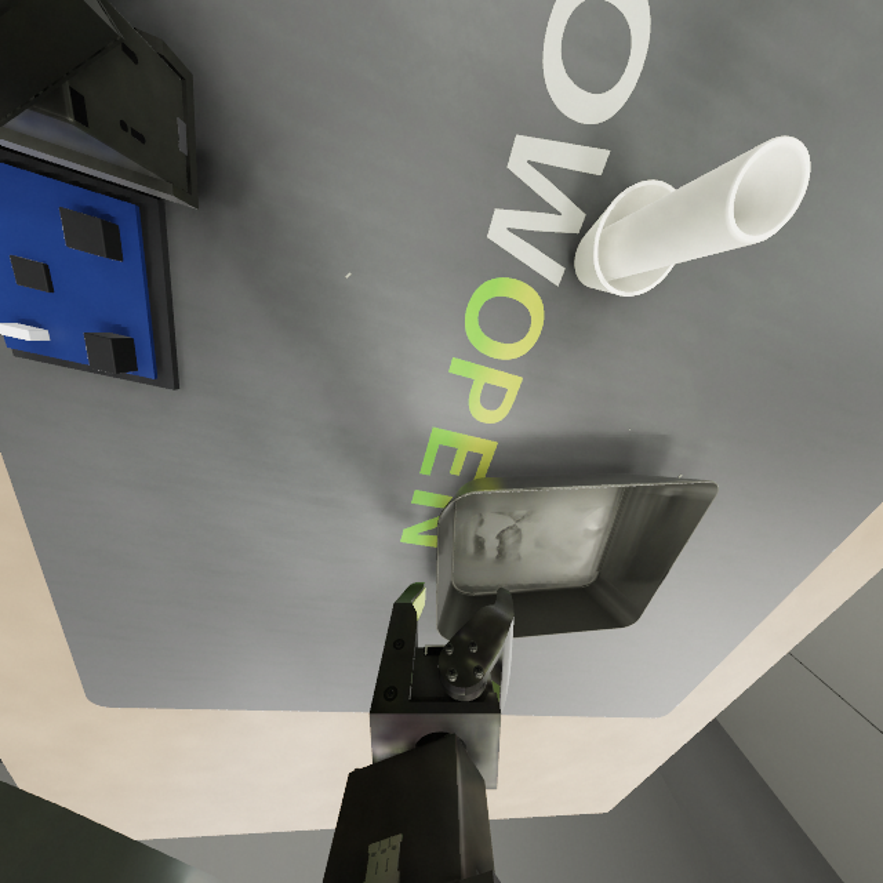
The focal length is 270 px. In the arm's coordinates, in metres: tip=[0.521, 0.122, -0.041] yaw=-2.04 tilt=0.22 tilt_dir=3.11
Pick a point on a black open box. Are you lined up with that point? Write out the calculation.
Black open box: pixel (622, 537)
Going straight down, the gripper lands at: (447, 556)
Gap right in the image: about 0.123 m
Gap up in the image: about -0.002 m
Image right, in the arm's axes = (cos(yaw), sin(yaw)) = (cos(-2.04), sin(-2.04)) = (-0.452, -0.892)
Image up, in the arm's axes = (-sin(yaw), cos(yaw)) = (0.892, -0.452)
Move = gap right * image right + gap up * image up = 0.123 * (-0.452, -0.892) + (-0.002) * (0.892, -0.452) = (-0.057, -0.109) m
Goal = tip + move = (0.521, 0.122) + (-0.057, -0.109) = (0.464, 0.013) m
Distance to move = sqrt((-0.057)^2 + (-0.109)^2) = 0.123 m
Lined up (within 0.02 m)? 0.123 >= 0.02, so no
